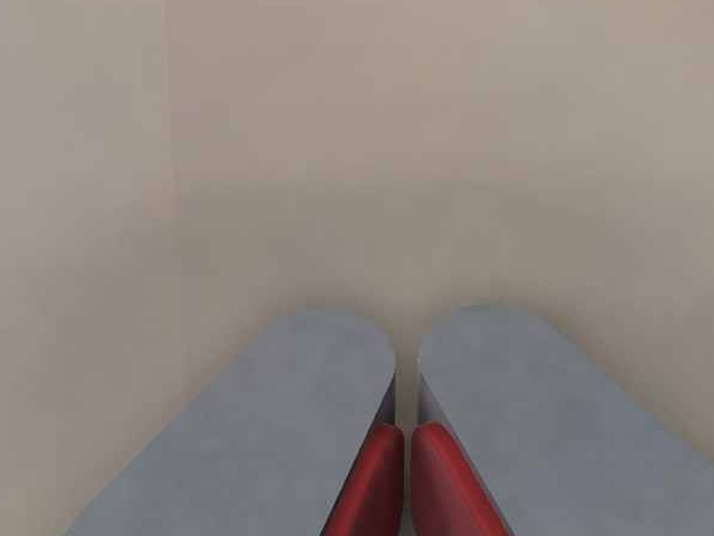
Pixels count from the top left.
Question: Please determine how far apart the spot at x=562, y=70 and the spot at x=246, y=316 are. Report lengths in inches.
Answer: 2.7 inches

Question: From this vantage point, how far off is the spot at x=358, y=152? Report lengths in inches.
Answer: 6.1 inches

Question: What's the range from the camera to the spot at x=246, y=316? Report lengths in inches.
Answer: 6.2 inches

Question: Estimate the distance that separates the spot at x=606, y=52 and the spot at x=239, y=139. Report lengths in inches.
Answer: 2.5 inches

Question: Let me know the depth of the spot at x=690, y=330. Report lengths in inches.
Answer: 6.2 inches

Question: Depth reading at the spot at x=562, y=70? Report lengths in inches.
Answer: 6.1 inches

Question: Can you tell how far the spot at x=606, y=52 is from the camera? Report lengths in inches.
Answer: 6.2 inches

